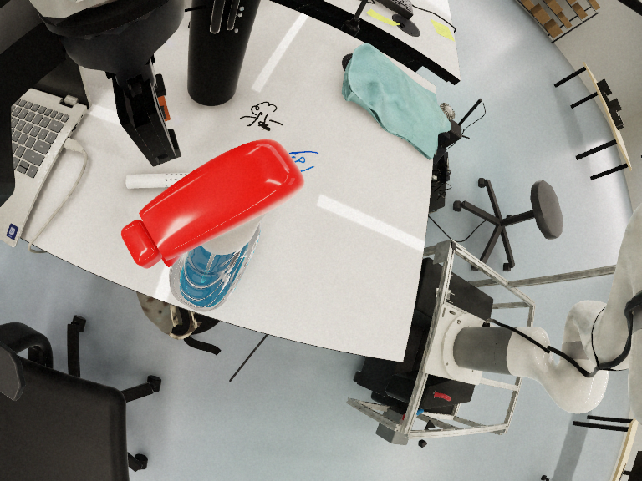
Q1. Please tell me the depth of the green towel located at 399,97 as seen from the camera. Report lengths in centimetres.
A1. 49.6cm

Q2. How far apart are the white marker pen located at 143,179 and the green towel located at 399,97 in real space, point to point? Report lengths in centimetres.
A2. 45.3cm

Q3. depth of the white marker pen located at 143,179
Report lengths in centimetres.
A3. 31.6cm

